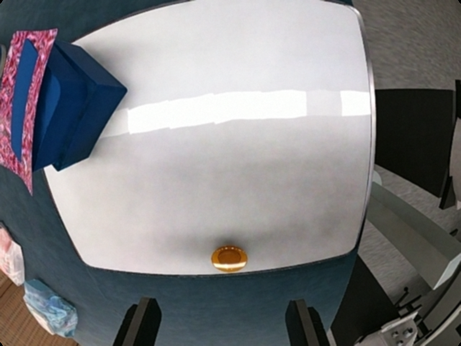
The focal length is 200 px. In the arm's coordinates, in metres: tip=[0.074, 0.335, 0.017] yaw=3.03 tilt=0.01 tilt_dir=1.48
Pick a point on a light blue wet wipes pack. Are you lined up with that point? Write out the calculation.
Light blue wet wipes pack: pixel (50, 302)
Where the gripper would land: (224, 248)
Offset right in the image ≈ -0.324 m
Offset up in the image ≈ -0.180 m
Image right, in the arm's axes = (cos(yaw), sin(yaw)) = (cos(3.03), sin(3.03)) = (-0.994, 0.111)
Image up, in the arm's axes = (-sin(yaw), cos(yaw)) = (-0.111, -0.994)
Move = offset right · image right + offset up · image up = -0.324 · (-0.994, 0.111) + (-0.180) · (-0.111, -0.994) = (0.342, 0.143) m
Target = tip + move = (0.074, 0.335) + (0.342, 0.143) = (0.416, 0.478) m
Length of the move = √(0.342² + 0.143²) = 0.371 m
Lined up (within 0.02 m)? 0.371 ≥ 0.02, so no
